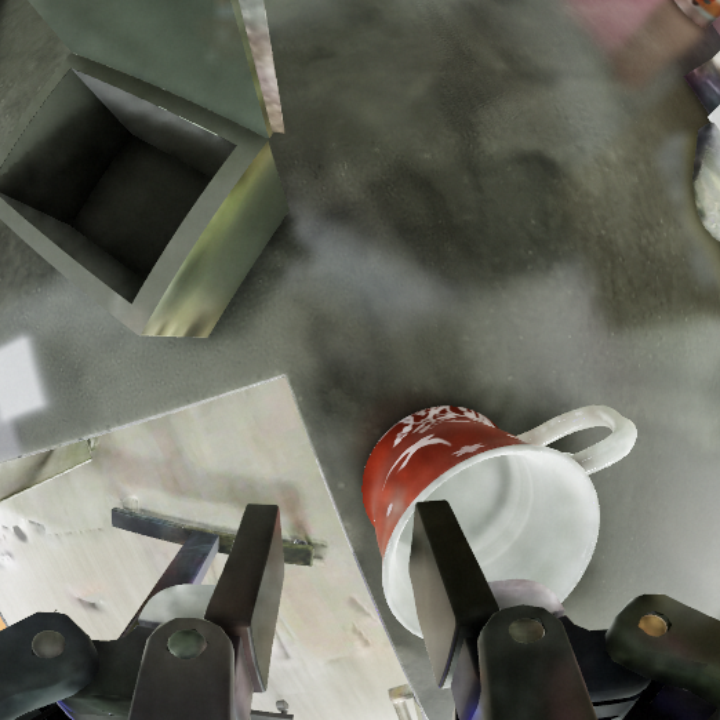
gripper tip distance to the dark box seen at (105, 142): 243 mm
the spot at pixel (87, 408) distance along gripper axis: 132 mm
forward fingertip travel left to the spot at pixel (628, 305): 144 mm
Up/down (gripper camera) from the tool axis to the spot at pixel (628, 305): up
required lateral move for the spot at pixel (87, 408): left
required lateral move for the spot at pixel (628, 305): right
